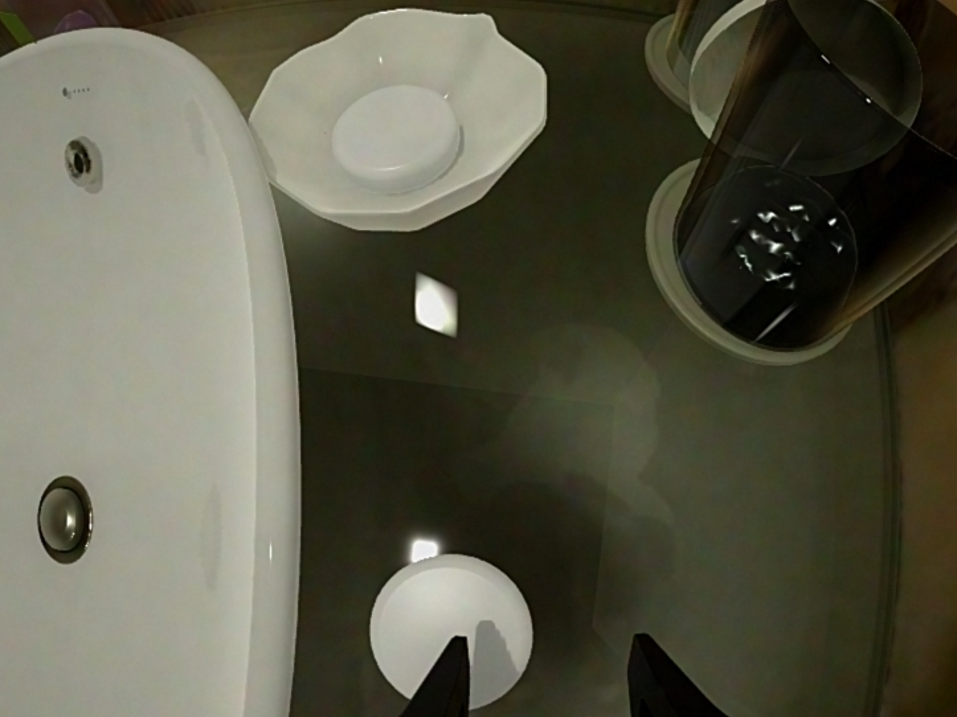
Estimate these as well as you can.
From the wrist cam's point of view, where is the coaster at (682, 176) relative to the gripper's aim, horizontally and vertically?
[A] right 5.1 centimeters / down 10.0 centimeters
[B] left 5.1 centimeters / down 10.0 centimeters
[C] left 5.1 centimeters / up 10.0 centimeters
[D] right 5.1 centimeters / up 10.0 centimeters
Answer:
D
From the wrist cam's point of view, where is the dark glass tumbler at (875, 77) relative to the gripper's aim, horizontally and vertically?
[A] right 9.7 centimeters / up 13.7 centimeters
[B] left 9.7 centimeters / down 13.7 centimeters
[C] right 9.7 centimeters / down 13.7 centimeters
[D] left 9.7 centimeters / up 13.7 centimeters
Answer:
A
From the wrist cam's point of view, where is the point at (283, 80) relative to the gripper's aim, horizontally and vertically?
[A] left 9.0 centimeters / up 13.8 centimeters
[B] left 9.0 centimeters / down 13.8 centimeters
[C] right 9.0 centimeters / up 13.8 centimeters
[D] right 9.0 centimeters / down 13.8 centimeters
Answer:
A
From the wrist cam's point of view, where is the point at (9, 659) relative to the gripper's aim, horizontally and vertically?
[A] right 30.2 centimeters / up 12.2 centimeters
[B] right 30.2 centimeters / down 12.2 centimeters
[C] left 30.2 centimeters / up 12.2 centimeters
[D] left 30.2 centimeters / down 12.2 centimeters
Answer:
D
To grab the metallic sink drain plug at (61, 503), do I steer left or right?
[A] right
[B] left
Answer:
B
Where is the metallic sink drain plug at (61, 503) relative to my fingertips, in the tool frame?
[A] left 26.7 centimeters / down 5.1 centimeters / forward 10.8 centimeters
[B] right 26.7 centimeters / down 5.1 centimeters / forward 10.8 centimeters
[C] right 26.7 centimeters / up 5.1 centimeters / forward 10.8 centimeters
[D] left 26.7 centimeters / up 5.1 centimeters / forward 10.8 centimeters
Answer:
A
